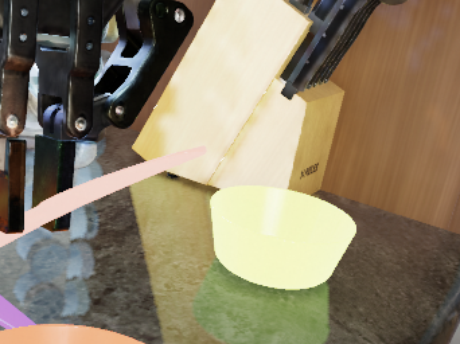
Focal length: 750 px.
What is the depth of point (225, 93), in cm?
73.5
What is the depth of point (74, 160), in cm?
30.3
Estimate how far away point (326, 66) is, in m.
0.733
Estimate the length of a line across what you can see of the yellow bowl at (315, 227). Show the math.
True size ≈ 10.5 cm
Edges: (212, 221), (342, 254)
Size in the image = √((342 - 212)² + (254 - 221)²) = 134 px
